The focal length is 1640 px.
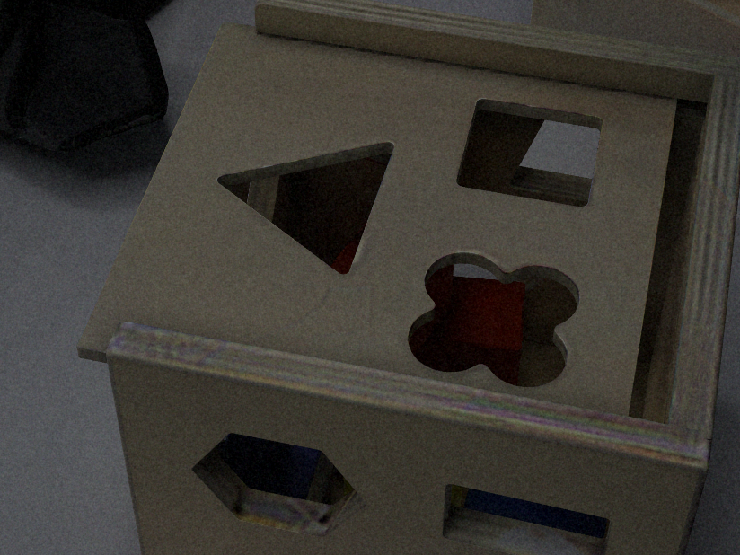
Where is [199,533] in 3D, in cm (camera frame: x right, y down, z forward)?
(-4.5, 6.7, 42.9)

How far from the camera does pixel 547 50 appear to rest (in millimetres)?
452

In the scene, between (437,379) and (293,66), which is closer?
(437,379)

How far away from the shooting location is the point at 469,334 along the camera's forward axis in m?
0.51

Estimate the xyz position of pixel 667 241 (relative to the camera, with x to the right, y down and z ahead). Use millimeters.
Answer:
(89, -11, 495)

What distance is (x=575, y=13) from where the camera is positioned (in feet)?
2.08

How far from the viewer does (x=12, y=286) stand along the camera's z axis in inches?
22.85

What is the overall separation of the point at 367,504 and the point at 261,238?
73 mm

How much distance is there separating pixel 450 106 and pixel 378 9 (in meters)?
0.04

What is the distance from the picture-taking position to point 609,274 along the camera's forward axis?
412 mm

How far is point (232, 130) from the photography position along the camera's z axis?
44.5 centimetres

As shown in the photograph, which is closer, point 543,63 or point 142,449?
point 142,449

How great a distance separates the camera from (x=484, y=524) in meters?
0.41

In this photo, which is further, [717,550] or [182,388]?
[717,550]

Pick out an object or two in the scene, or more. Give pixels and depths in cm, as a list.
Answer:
- wooden shape sorter [173, 321]: 40.0 cm

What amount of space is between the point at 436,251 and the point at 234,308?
0.05 meters

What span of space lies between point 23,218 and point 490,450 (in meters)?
0.28

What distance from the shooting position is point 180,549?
17.21 inches
